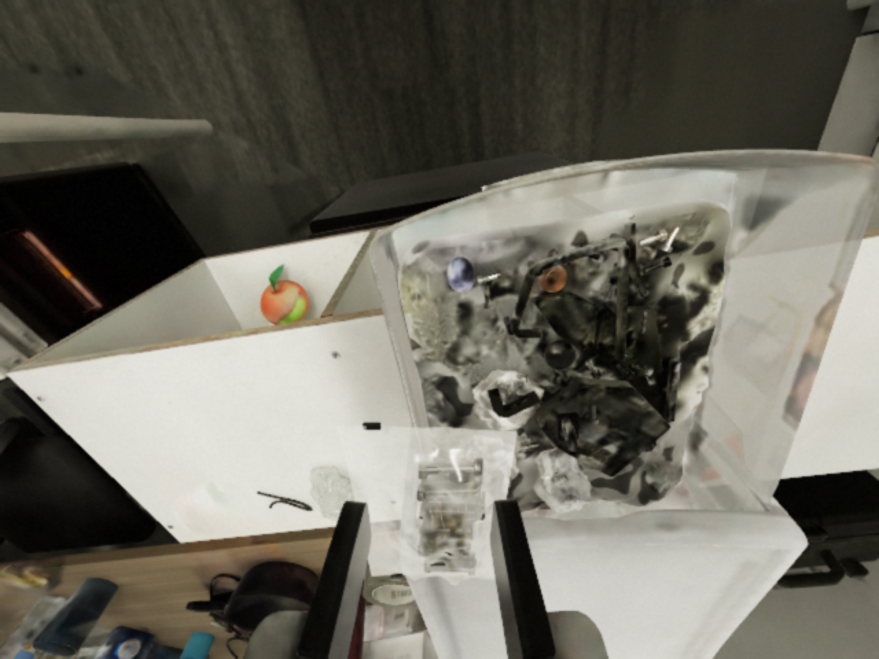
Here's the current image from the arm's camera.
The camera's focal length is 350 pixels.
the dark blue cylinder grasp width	2.7 inches
